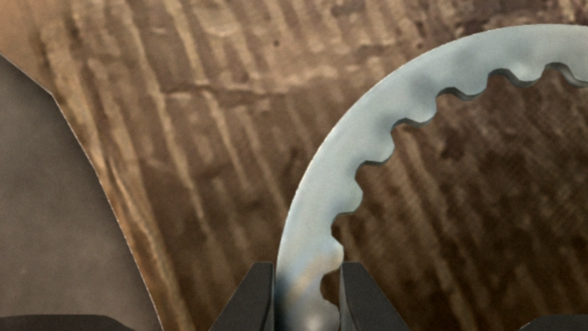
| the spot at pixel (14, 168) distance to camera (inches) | 8.1 |
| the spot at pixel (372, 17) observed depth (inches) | 8.1 |
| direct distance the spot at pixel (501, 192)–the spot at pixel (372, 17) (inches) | 2.6 |
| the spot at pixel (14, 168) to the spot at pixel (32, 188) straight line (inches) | 0.3 |
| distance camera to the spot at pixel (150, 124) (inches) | 7.7 |
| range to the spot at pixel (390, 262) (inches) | 7.4 |
